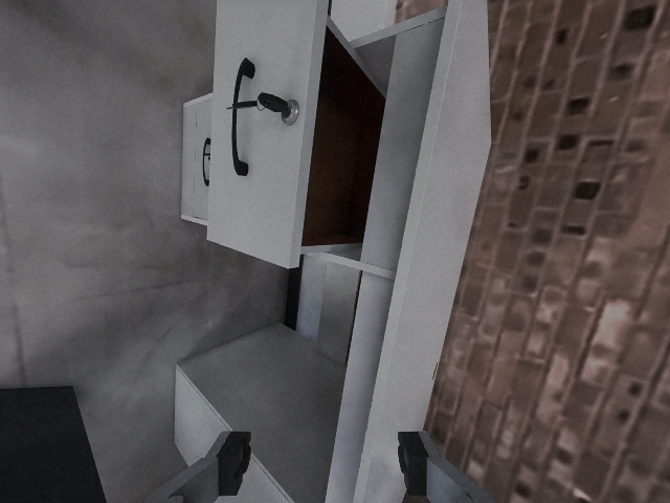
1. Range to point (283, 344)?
Point (283, 344) sits about 97.7cm away.
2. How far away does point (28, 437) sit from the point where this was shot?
42.3cm from the camera.
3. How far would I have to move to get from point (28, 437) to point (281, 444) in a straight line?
48.2cm or so.
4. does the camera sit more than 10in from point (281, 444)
Yes.
